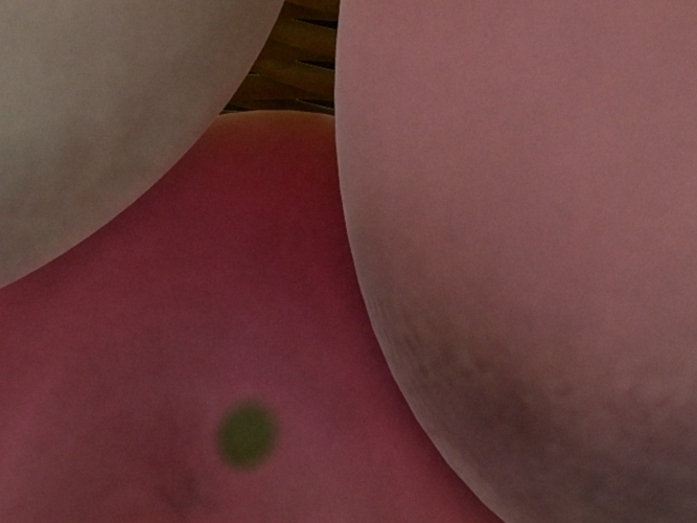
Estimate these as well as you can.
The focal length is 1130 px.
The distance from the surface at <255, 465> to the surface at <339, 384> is 1 centimetre.
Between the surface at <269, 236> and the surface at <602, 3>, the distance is 5 centimetres.
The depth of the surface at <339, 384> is 9 centimetres.
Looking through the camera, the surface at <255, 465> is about 9 centimetres away.
